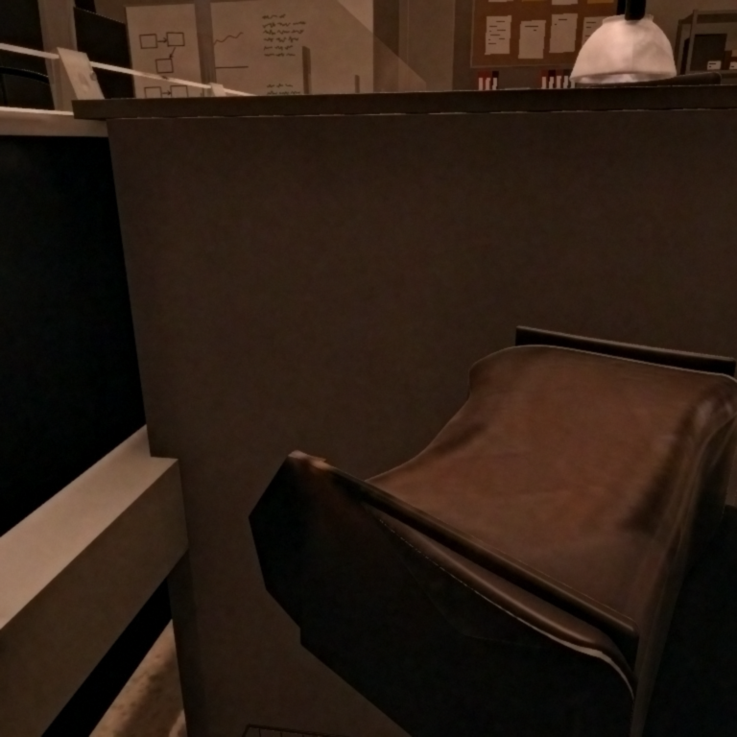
**What's the additional depth of the white bowl @ (605, 63) compared with the surface at (594, 432)?
(A) 33 centimetres
(B) 51 centimetres
(C) 21 centimetres**
B

**What's the additional depth of the surface at (461, 457) compared with the surface at (457, 600)?
(A) 6 centimetres
(B) 40 centimetres
(C) 12 centimetres
(D) 22 centimetres**
A

**What's the additional depth of the surface at (699, 428) compared with the surface at (475, 506)?
(A) 5 centimetres
(B) 7 centimetres
(C) 11 centimetres
(D) 18 centimetres**
B

**Could you check which is nearer to the camera, the surface at (390, 619) or the surface at (86, 417)?
(A) the surface at (86, 417)
(B) the surface at (390, 619)**
B

